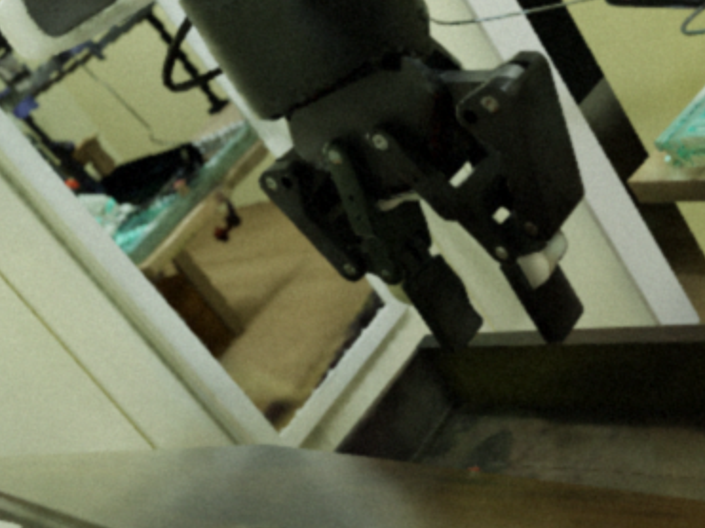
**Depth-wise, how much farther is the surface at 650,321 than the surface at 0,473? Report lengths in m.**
1.34

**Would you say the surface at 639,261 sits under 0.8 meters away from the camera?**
no

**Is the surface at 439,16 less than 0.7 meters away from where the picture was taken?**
no

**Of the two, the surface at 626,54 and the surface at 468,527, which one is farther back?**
surface at 626,54

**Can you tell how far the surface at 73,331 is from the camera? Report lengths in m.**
1.34

